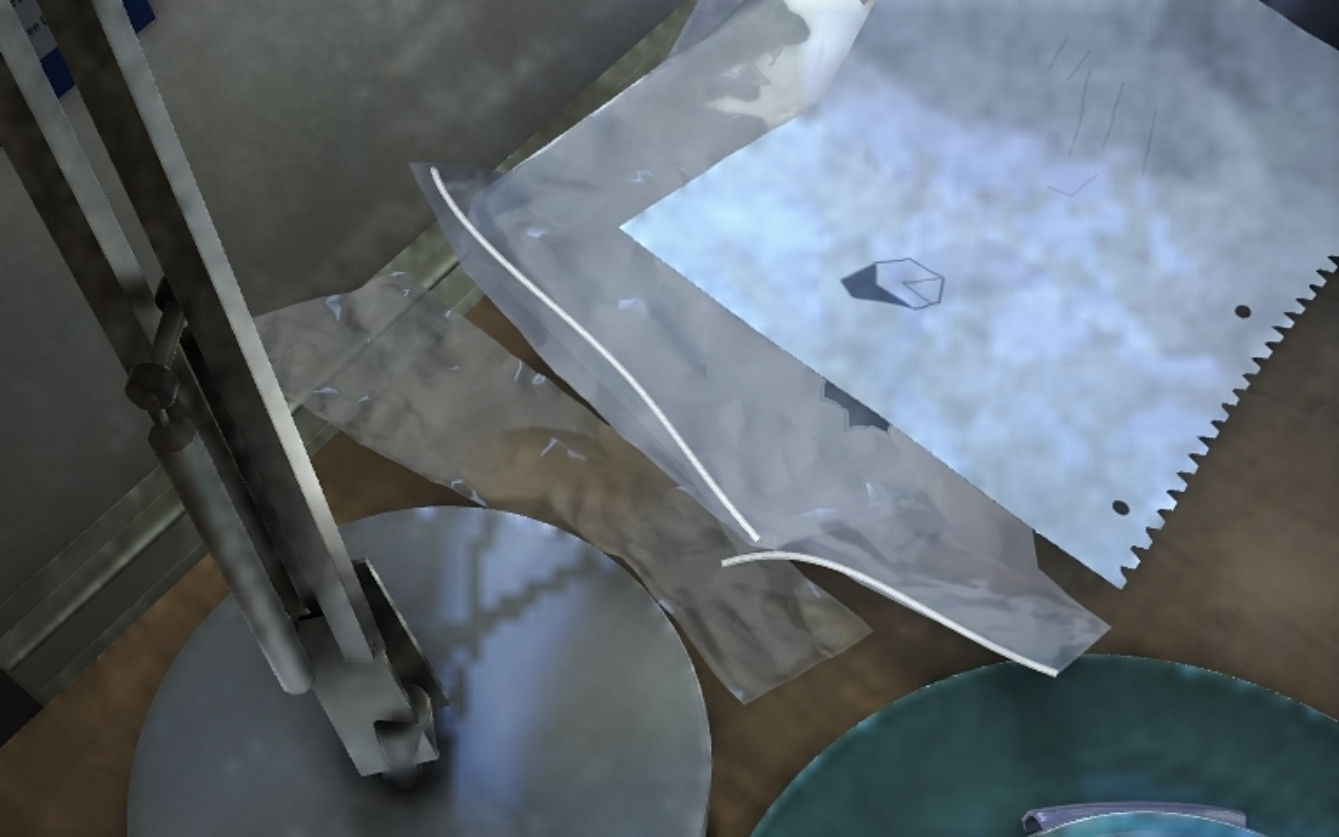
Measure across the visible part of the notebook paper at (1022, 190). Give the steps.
Physical span ≈ 22.7 cm
Edges: (802, 43), (1269, 355)
Span in the image = sqrt((1269 - 802)^2 + (355 - 43)^2) = 562 px
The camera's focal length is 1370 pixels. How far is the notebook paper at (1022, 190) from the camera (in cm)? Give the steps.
Depth = focal length * physical span / span in the image = 1370 * 22.7 / 562 = 55.3 cm
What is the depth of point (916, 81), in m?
0.562
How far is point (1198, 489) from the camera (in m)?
0.493
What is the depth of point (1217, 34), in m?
0.552
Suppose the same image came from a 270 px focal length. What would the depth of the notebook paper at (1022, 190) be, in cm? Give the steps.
Depth = focal length * physical span / span in the image = 270 * 22.7 / 562 = 10.9 cm
